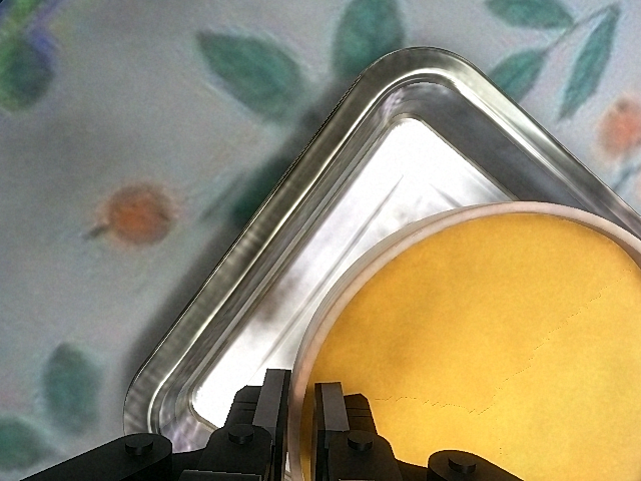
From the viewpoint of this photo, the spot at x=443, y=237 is 14.1cm away.
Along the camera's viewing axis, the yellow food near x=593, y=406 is 16.4cm out.
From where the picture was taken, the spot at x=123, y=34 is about 18.3cm away.
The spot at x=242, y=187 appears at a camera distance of 20.2cm.
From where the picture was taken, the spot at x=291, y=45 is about 19.8cm away.
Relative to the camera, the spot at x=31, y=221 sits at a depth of 18.8cm.
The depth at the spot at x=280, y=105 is 20.0cm.
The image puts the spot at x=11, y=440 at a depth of 19.8cm.
